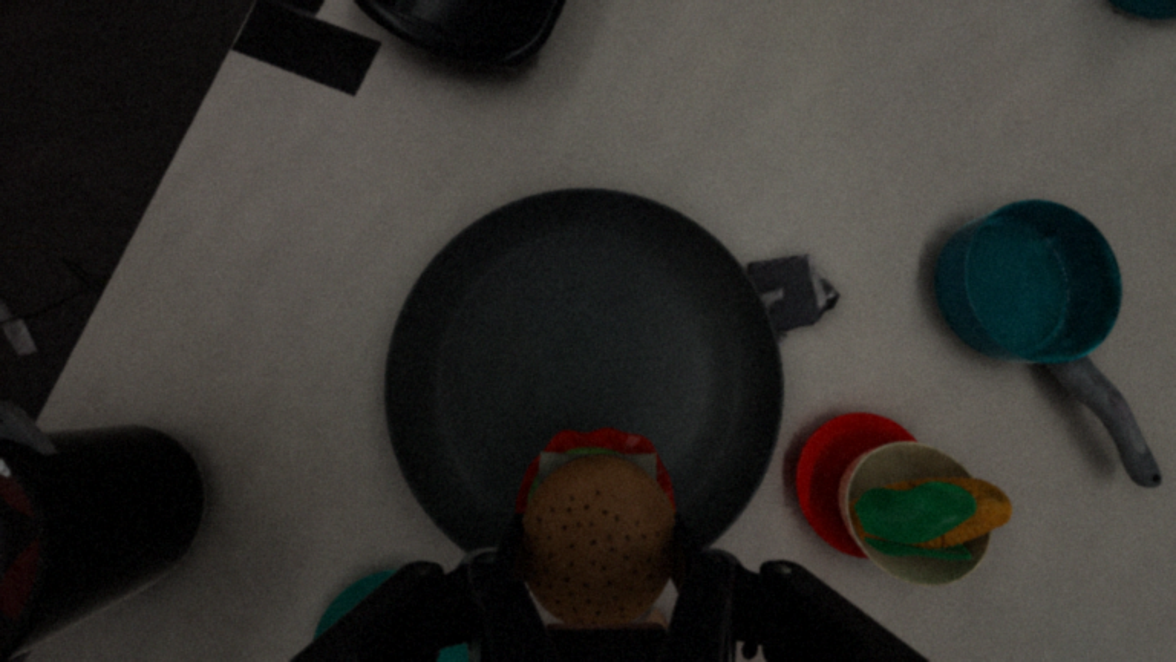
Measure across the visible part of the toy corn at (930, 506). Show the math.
Real size ~ 4.5 cm
Edge pixels: (930, 478), (930, 557)
Apparent size = 557 - 478 = 79 px
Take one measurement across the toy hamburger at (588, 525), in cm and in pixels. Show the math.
Real size ~ 5.9 cm
Edge pixels: (522, 525), (673, 525)
Apparent size = 673 - 522 = 151 px
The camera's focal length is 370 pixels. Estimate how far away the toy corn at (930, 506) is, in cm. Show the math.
Distance = focal length * real size / apparent size = 370 * 4.5 / 79 = 21.1 cm
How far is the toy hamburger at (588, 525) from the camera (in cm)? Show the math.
Distance = focal length * real size / apparent size = 370 * 5.9 / 151 = 14.5 cm
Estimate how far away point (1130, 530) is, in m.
0.26
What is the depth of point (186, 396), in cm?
25.8
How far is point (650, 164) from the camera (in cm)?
28.4
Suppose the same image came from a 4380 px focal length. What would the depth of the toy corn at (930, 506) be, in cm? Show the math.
Distance = focal length * real size / apparent size = 4380 * 4.5 / 79 = 249.5 cm
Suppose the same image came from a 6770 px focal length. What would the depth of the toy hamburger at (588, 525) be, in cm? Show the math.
Distance = focal length * real size / apparent size = 6770 * 5.9 / 151 = 264.5 cm
